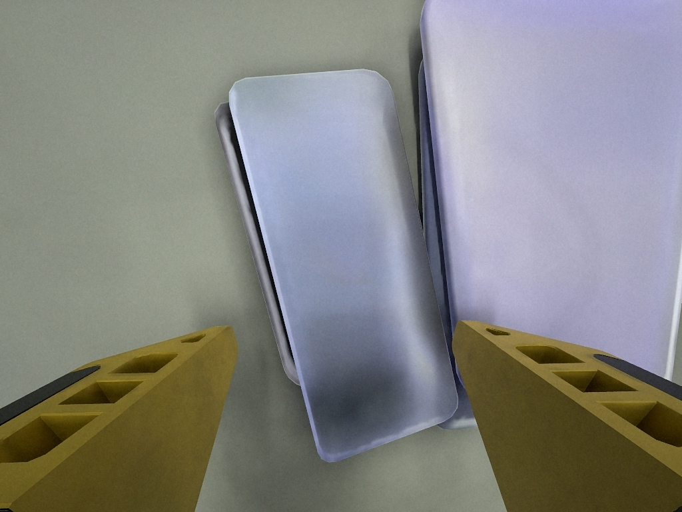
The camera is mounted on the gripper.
what is distance of point (551, 60) to the camera
In cm, please. roughly 9.1 cm
Between point (188, 201) and point (545, 181), which is further from where the shot was taken? point (188, 201)
please estimate depth for the pale phone located at (331, 171)
In cm, please. roughly 10.2 cm
